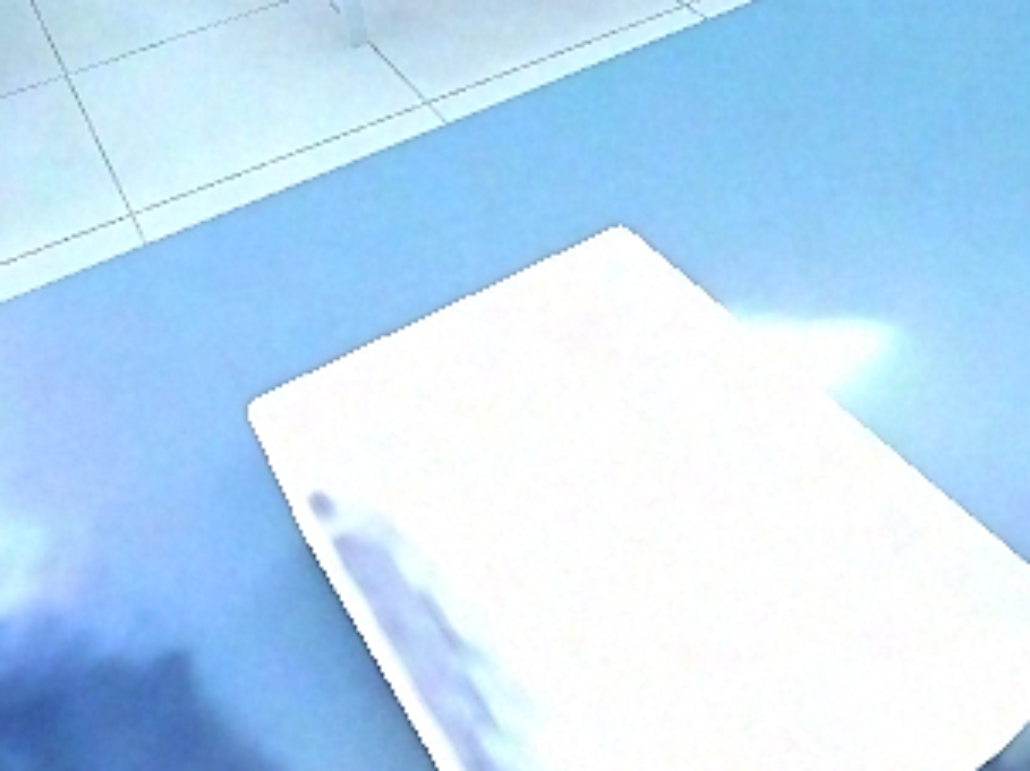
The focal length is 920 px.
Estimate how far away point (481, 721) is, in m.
0.17
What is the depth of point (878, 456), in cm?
19.8
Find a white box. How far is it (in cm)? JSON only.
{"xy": [718, 691], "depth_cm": 17.0}
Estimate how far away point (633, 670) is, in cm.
17.4
